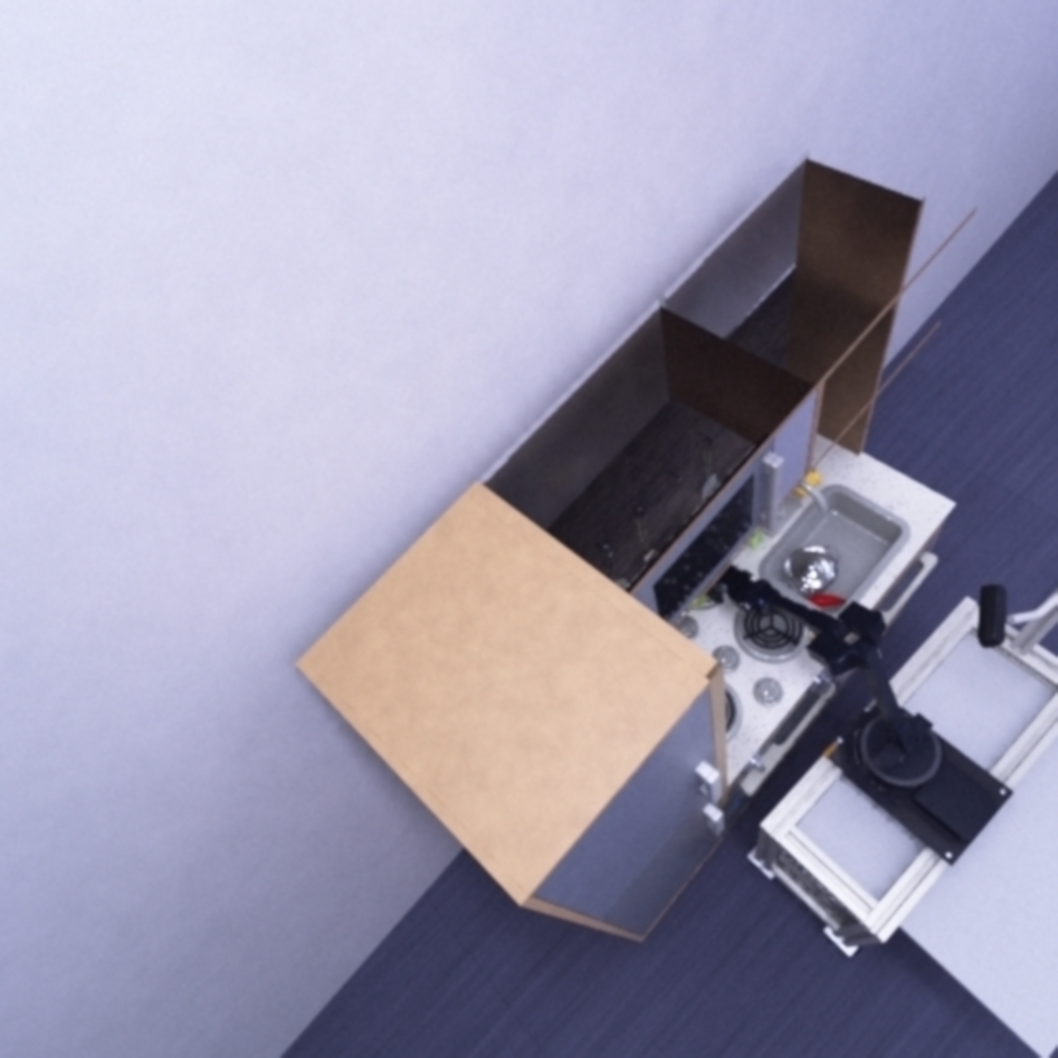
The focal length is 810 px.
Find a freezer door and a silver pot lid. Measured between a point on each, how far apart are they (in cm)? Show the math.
Freezer door: pixel (584, 885), depth ≈ 97.6 cm
Silver pot lid: pixel (809, 571), depth ≈ 158.2 cm
Gap across the image ≈ 59.4 cm
Depth gap = 158.2 − 97.6 = 60.6 cm
Distance = √(gap across the image² + depth gap²) = √(59.4² + 60.6²) = 84.9 cm
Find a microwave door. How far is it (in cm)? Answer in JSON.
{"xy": [676, 571], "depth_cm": 99.7}
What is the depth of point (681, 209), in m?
1.165
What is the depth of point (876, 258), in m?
1.244
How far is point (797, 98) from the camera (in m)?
1.228
